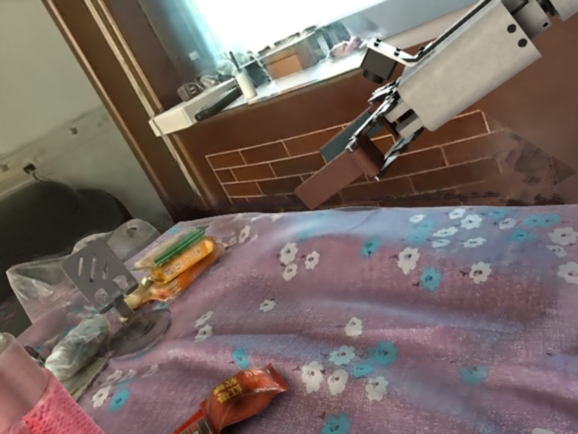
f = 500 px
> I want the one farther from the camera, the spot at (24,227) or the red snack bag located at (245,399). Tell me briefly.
the spot at (24,227)
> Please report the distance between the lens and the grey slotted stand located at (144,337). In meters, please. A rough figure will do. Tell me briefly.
It's 0.59 m away.
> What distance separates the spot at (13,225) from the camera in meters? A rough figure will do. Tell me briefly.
Approximately 1.54 m.
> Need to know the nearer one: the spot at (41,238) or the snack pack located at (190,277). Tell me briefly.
the snack pack located at (190,277)
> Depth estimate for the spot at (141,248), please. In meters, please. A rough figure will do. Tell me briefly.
Estimated at 1.50 m.
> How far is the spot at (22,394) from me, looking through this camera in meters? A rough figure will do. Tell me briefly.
About 0.35 m.
